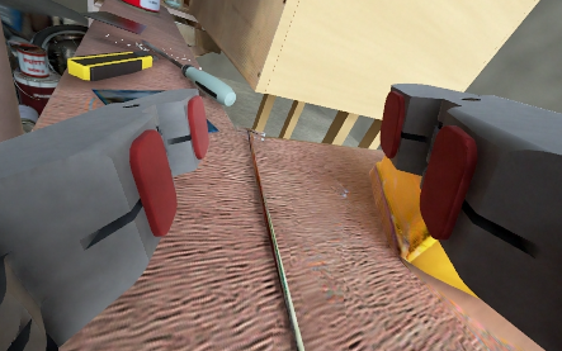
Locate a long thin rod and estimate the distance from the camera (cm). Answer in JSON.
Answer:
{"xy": [264, 208], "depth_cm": 18.9}

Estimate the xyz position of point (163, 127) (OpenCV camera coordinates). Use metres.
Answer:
(-0.052, -0.021, 0.102)

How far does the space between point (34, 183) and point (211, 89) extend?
1.007ft

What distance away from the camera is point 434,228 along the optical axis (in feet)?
0.23

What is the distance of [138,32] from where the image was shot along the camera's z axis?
1.502ft

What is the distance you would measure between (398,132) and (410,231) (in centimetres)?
13.0

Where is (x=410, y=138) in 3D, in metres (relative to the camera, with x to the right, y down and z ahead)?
(0.057, -0.017, 0.107)

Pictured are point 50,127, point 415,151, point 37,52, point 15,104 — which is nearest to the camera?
point 50,127

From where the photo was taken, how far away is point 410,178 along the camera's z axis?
22.5cm

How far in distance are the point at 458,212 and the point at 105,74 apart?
0.34 metres

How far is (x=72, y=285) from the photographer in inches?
1.96

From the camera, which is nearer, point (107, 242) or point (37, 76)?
point (107, 242)

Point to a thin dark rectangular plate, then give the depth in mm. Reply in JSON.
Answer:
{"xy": [128, 24], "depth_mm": 474}

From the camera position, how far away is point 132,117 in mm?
72

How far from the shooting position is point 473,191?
0.183ft

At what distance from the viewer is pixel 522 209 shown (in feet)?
0.15

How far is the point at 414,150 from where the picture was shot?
0.11 meters

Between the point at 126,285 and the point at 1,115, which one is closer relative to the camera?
the point at 126,285

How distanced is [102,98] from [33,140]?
0.732ft
